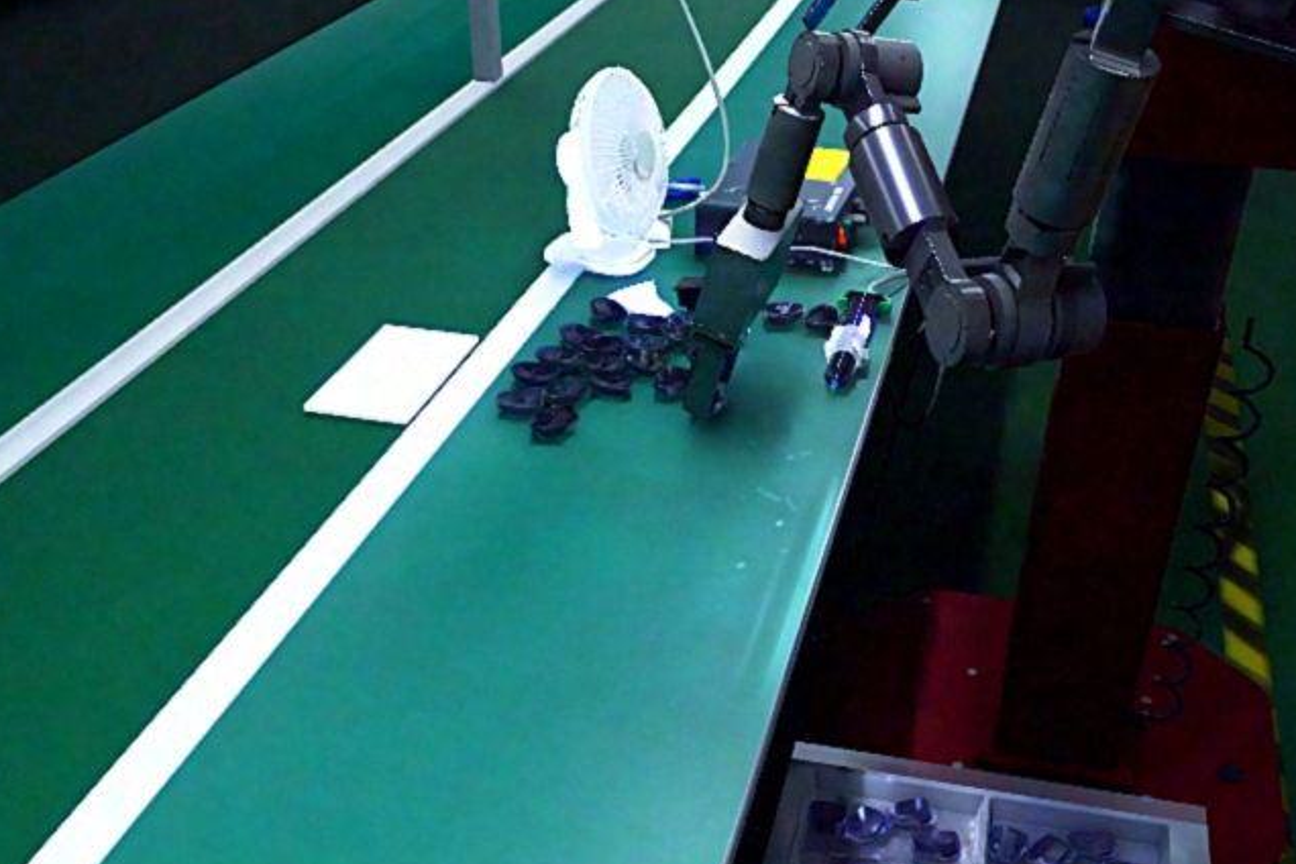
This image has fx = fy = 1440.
Compute the depth of the white desk fan in camera coordinates.
A) 1.54 meters
B) 0.86 meters
C) 4.89 meters
D) 2.74 meters
A)
What would a ruler say the white desk fan is, lengthwise?
A) 0.11 meters
B) 0.06 meters
C) 0.03 meters
D) 0.21 meters
D)
